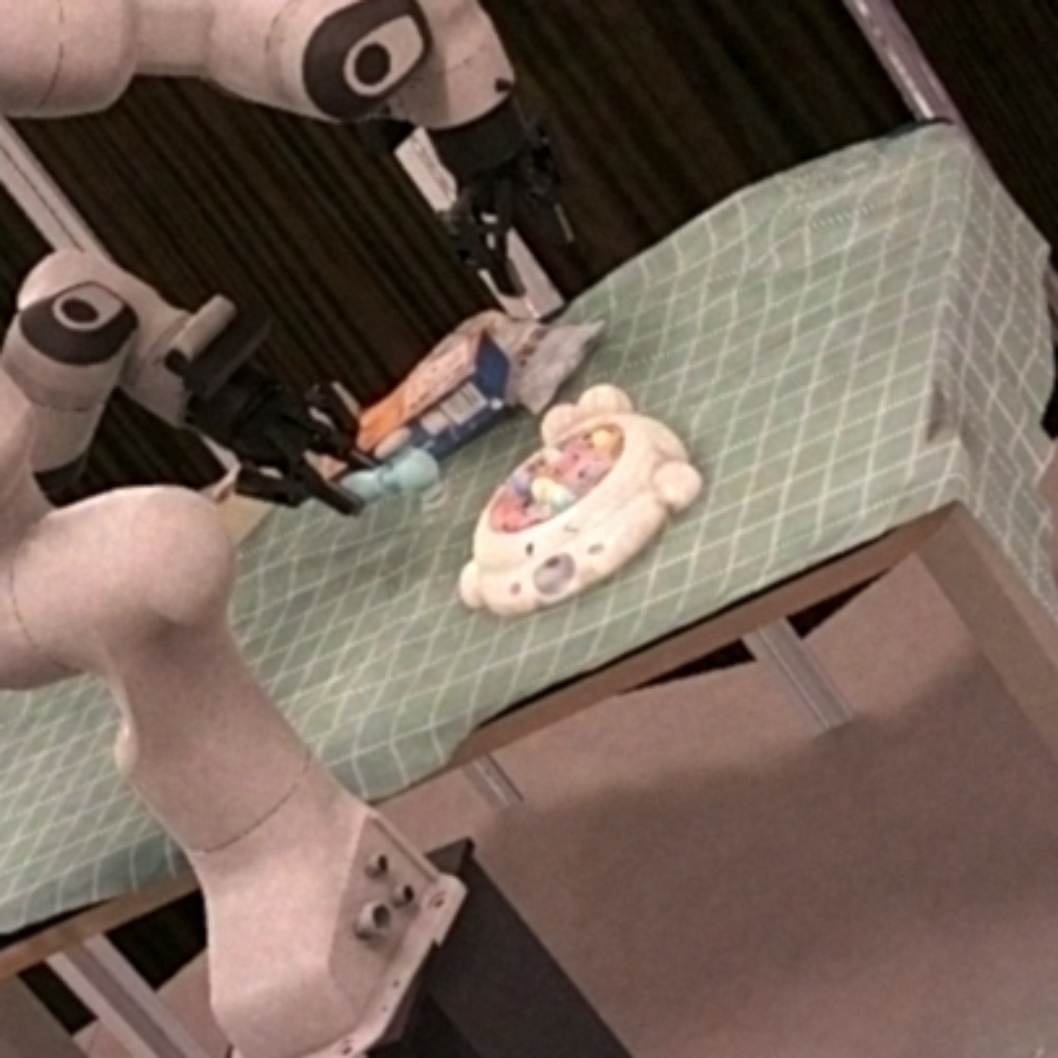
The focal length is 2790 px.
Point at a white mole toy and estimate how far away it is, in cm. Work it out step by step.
Pixel: (587, 538)
Edges: (466, 604), (656, 422)
Size in pixels = sqrt((656 - 466)**2 + (604 - 422)**2) = 263 px
True size ~ 21.9 cm
Distance from the camera = focal length * true size / size in pixels = 2790 * 21.9 / 263 = 232.3 cm
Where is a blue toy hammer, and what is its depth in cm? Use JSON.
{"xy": [420, 467], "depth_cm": 229.3}
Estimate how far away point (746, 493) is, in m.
2.214
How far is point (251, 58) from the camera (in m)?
2.074
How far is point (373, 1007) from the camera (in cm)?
187.6
